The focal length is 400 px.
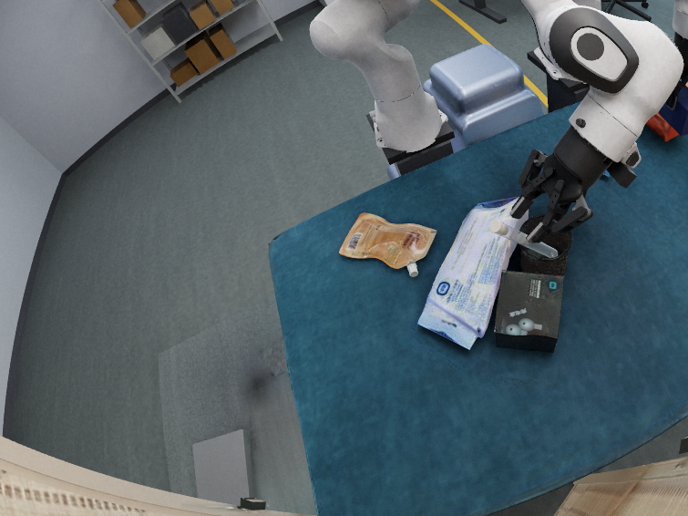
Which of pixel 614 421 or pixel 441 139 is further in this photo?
pixel 441 139

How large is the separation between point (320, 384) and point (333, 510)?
0.230m

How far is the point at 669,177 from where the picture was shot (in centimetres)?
62.4

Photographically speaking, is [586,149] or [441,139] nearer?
[586,149]

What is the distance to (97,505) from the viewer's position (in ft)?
1.084

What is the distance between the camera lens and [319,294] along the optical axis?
809 mm

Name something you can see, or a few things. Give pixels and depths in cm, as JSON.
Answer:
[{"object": "black box", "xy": [528, 321], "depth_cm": 54.8}, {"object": "orange pouch", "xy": [383, 243], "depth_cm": 78.6}]

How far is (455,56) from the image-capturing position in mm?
1028

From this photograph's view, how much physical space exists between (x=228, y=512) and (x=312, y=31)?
82.3 centimetres

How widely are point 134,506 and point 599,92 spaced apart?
0.755 m

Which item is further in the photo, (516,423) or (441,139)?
(441,139)

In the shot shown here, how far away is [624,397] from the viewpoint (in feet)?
1.588

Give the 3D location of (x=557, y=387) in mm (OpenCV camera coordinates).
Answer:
(330, 198, 540)

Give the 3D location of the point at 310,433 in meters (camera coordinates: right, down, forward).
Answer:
(-0.061, 0.307, 0.659)

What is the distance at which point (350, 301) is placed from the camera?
772mm

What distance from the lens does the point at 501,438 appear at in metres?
0.535

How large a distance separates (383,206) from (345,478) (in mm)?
553

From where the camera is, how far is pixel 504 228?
0.537 metres
